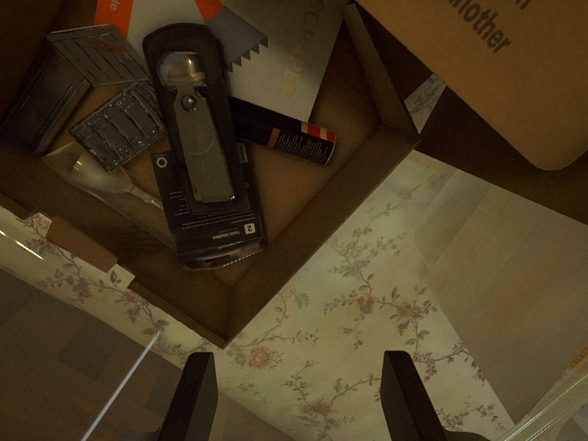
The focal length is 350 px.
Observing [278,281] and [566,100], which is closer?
[566,100]

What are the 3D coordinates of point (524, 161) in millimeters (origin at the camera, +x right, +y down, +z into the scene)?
(126, -32, 190)

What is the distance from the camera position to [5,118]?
325mm

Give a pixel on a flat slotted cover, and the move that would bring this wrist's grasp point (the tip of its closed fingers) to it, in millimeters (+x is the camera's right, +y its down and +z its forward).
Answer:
(92, 44), offset (-160, -187, 154)

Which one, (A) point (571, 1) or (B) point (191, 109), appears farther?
(B) point (191, 109)

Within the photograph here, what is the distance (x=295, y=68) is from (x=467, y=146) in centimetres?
15.3

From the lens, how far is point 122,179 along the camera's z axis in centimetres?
33.2

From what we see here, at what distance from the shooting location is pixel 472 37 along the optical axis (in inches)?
5.10

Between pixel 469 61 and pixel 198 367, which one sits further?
pixel 469 61

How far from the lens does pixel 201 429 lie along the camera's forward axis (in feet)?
0.32

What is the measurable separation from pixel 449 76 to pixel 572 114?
0.176 feet

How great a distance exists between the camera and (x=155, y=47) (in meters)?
0.28

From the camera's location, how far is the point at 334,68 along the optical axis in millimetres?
334

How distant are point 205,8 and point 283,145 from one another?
0.12 m

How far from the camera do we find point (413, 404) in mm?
90

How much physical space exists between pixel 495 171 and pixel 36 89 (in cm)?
36.9

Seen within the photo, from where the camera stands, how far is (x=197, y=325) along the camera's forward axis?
301mm

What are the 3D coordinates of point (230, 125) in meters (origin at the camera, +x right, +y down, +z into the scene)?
(-0.053, -0.079, 0.292)
